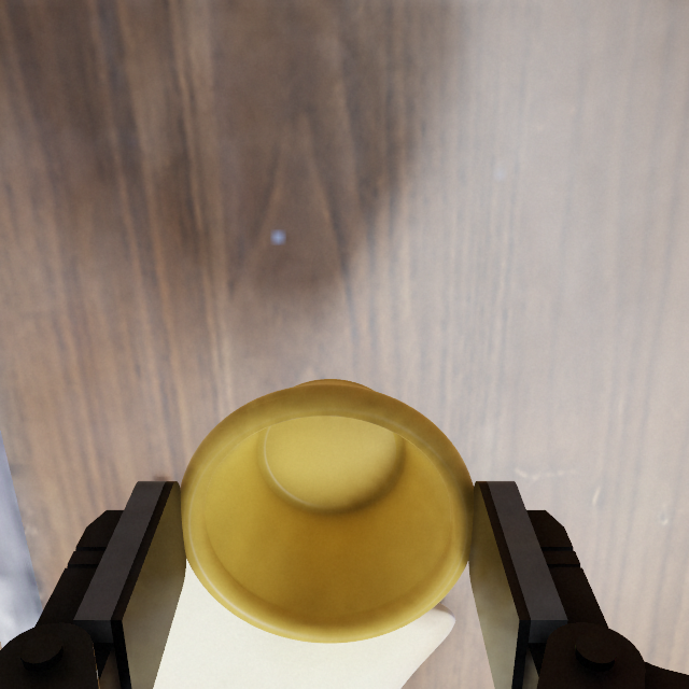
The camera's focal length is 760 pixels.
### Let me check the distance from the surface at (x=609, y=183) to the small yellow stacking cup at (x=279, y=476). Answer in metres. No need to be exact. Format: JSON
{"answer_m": 0.11}

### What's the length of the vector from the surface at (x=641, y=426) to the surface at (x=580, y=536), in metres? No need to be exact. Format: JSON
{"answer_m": 0.04}

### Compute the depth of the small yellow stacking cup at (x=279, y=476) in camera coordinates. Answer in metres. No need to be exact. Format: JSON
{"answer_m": 0.17}

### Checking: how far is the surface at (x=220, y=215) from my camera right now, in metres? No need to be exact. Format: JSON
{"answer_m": 0.20}

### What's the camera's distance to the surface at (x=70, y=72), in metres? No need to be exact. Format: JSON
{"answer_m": 0.19}

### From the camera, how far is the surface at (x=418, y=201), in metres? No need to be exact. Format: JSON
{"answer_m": 0.20}

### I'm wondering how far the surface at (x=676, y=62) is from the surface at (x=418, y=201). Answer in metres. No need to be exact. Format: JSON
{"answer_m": 0.07}

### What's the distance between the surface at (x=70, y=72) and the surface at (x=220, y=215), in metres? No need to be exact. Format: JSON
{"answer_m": 0.05}

